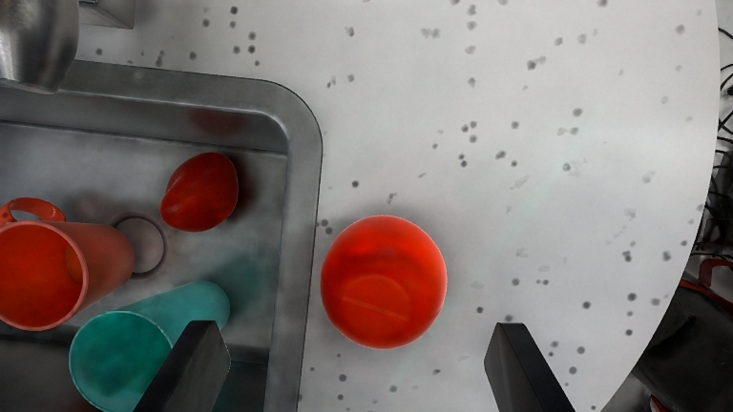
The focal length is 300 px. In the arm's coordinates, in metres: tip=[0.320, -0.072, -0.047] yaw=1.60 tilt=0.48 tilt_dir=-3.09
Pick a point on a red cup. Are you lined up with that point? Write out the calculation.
Red cup: pixel (87, 265)
Going straight down, the gripper lands at: (360, 286)
Offset right in the image ≈ -0.143 m
Offset up in the image ≈ 0.002 m
Image right, in the arm's axes = (cos(yaw), sin(yaw)) = (cos(1.60), sin(1.60)) = (-0.029, 1.000)
Image up, in the arm's axes = (-sin(yaw), cos(yaw)) = (-1.000, -0.029)
Move = offset right × image right + offset up × image up = -0.143 × (-0.029, 1.000) + 0.002 × (-1.000, -0.029) = (0.002, -0.143) m
New position = tip + move = (0.320, -0.072) + (0.002, -0.143) = (0.322, -0.215) m
Length of the move = √(0.002² + (-0.143)²) = 0.143 m
Lined up (within 0.02 m)? 0.143 ≥ 0.02, so no
